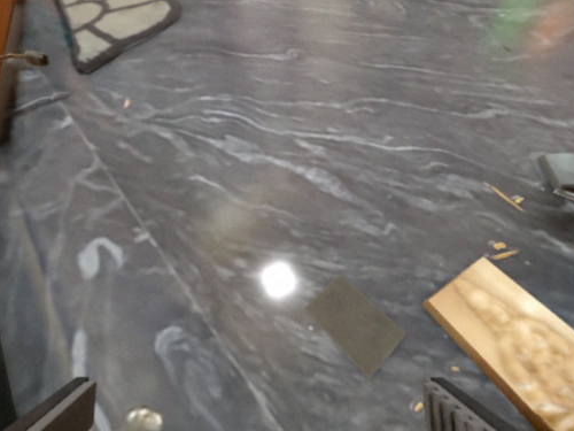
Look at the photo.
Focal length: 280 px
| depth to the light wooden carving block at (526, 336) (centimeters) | 33.9 |
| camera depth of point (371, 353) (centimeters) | 35.9 |
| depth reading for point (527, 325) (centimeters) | 34.6 |
